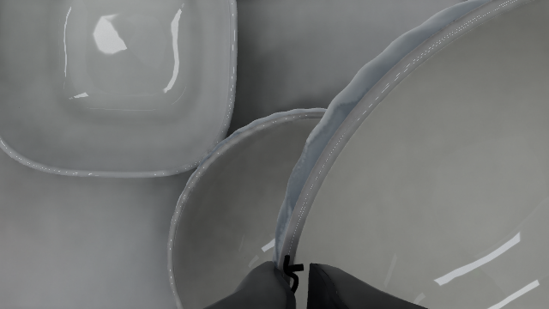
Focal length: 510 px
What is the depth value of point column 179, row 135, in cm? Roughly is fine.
Somewhere near 23 centimeters.
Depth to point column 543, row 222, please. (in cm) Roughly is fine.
15 centimeters.
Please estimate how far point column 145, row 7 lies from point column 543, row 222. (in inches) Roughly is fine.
7 inches
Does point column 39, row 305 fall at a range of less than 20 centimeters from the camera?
nope
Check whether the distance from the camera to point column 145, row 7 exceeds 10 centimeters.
yep
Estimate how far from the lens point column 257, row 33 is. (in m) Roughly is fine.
The camera is 0.25 meters from point column 257, row 33.
